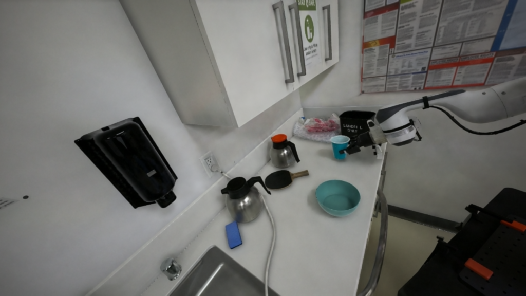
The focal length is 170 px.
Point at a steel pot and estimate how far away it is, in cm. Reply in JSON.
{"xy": [280, 159], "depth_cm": 98.9}
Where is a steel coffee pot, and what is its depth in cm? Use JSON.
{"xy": [242, 209], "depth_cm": 70.8}
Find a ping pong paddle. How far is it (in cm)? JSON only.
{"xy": [285, 181], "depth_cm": 91.3}
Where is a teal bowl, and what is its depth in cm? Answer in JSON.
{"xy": [337, 201], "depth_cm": 73.4}
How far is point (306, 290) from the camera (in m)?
0.50
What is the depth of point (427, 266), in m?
0.46
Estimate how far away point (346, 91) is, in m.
1.18
